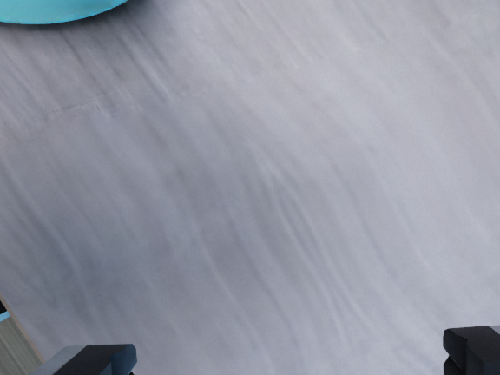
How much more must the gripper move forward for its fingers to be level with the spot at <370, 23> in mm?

The spot at <370, 23> is 144 millimetres ahead.

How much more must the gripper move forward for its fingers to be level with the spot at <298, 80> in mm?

About 144 millimetres along the axis.

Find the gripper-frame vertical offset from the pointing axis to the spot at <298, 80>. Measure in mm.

107 millimetres up in the tool frame.

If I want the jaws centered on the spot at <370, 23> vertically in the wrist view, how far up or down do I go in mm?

Just 145 millimetres up.

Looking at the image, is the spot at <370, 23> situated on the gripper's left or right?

Right, judging by the image.

